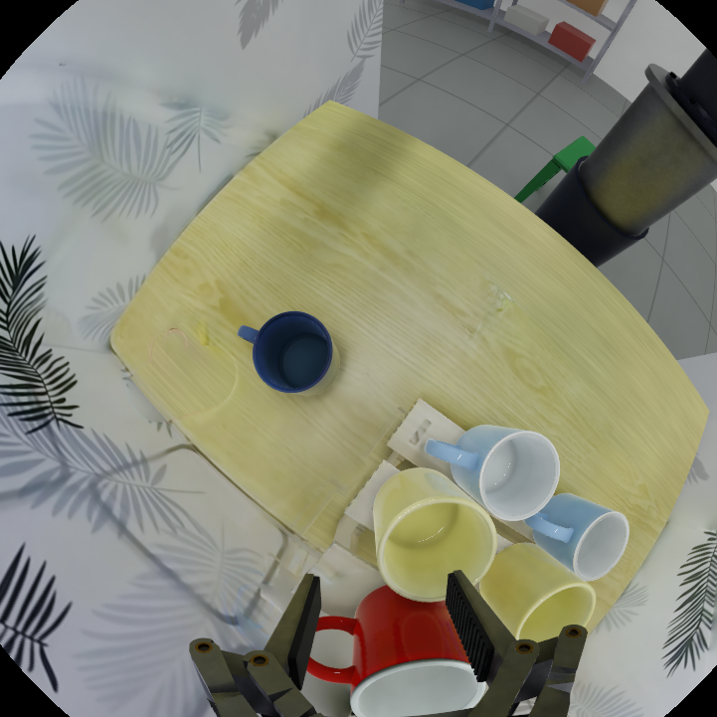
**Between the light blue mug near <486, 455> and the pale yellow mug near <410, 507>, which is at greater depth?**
light blue mug

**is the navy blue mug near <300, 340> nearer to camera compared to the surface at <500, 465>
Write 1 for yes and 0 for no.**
0

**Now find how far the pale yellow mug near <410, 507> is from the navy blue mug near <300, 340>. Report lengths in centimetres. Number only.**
26.4

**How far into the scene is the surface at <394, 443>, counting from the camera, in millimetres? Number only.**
331

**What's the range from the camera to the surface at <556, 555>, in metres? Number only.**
0.250

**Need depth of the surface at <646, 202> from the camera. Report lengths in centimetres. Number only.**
28.3

